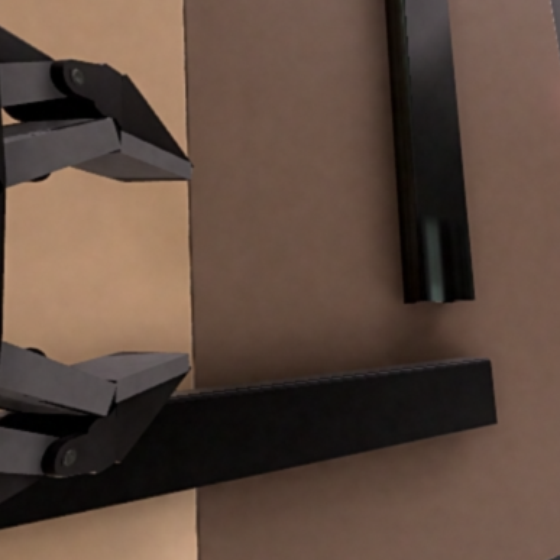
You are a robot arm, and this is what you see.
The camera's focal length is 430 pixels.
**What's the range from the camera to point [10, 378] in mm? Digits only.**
100

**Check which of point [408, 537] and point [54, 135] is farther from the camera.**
point [408, 537]

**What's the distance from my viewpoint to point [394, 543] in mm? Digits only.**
237

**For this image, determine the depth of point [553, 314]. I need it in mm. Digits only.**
283

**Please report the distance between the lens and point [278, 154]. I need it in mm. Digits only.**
247

